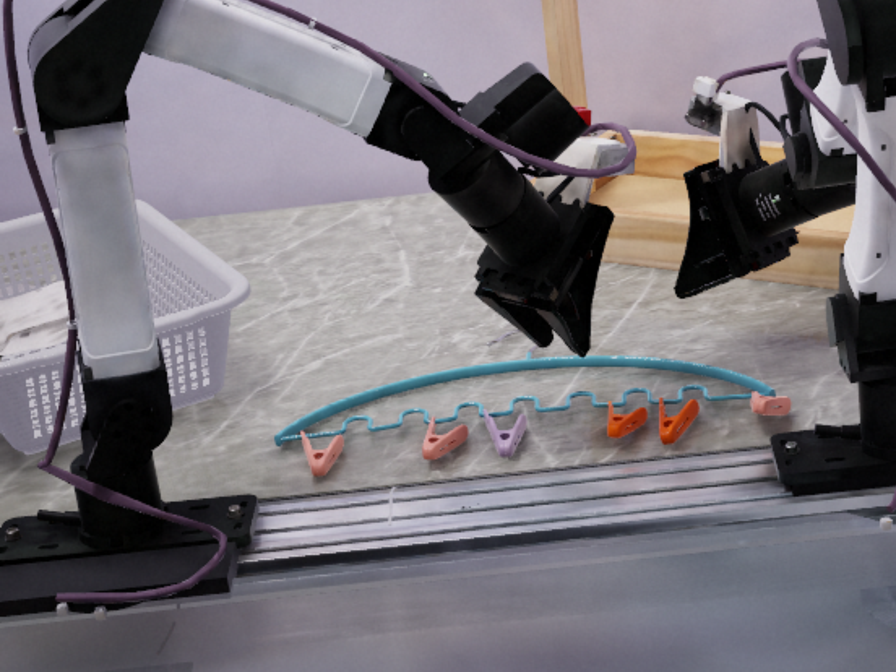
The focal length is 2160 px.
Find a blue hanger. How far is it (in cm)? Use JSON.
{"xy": [620, 424], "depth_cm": 175.4}
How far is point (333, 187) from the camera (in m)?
2.386
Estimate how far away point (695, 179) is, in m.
1.832
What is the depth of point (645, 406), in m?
1.833
